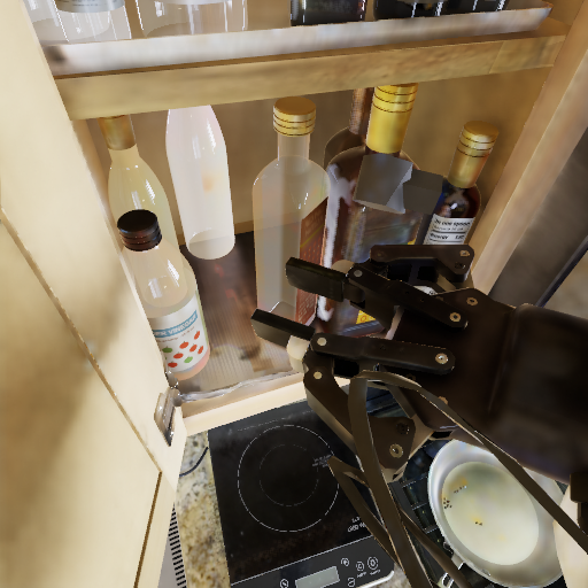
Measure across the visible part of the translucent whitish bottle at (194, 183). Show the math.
Real size ≈ 6.5 cm
Opposite edges: (173, 186), (228, 180)
Apparent size = √((228 - 173)² + (186 - 180)²) = 55 px
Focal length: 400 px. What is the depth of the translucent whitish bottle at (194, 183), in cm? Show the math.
Distance from the camera = focal length × real size / apparent size = 400 × 6.5 / 55 = 47.3 cm
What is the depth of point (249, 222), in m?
0.608
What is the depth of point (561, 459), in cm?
16.0
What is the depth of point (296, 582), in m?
0.686
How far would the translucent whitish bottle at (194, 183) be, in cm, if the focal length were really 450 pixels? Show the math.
Distance from the camera = focal length × real size / apparent size = 450 × 6.5 / 55 = 53.2 cm
